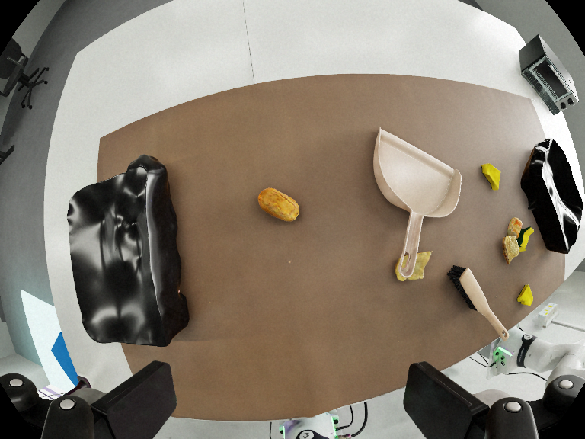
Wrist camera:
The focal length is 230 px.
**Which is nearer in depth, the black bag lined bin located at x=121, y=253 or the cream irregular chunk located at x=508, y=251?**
The black bag lined bin

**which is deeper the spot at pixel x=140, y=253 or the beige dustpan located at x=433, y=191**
The beige dustpan located at x=433, y=191

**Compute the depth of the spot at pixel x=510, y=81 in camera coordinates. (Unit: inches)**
About 19.9 in

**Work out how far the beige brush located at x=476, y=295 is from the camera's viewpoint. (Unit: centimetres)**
About 39.5 cm

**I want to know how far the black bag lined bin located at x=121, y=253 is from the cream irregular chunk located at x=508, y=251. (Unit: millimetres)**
About 920 mm

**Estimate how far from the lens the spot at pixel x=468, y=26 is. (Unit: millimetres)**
About 525 mm

